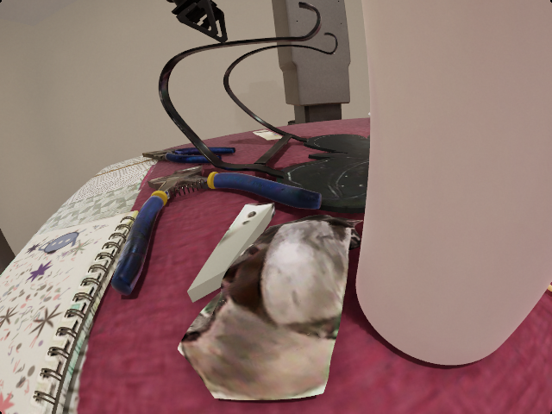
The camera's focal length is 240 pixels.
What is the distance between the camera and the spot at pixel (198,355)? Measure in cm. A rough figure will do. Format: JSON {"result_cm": 7}
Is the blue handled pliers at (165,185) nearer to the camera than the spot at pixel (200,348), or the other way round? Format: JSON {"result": "spot at pixel (200,348)"}
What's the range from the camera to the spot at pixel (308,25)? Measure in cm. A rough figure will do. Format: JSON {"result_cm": 51}
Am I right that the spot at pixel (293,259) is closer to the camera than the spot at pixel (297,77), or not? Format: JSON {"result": true}
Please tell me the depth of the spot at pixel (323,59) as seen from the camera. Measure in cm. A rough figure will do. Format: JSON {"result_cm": 56}
